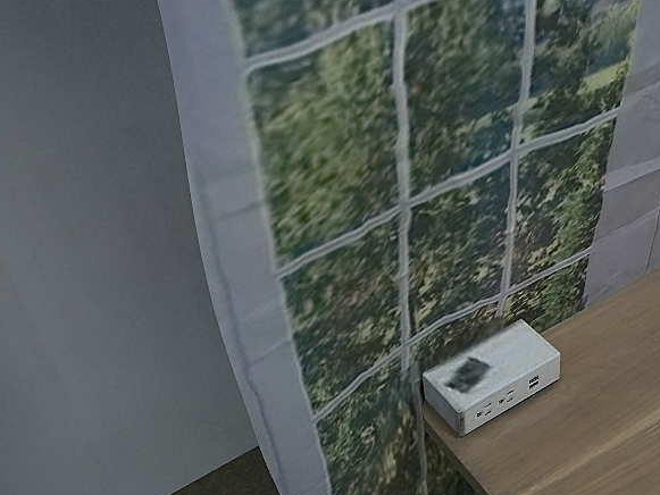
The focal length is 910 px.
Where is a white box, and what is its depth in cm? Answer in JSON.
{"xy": [476, 378], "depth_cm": 99.8}
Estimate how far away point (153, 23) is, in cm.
141.8
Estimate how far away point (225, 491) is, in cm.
200.0
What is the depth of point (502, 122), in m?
0.843
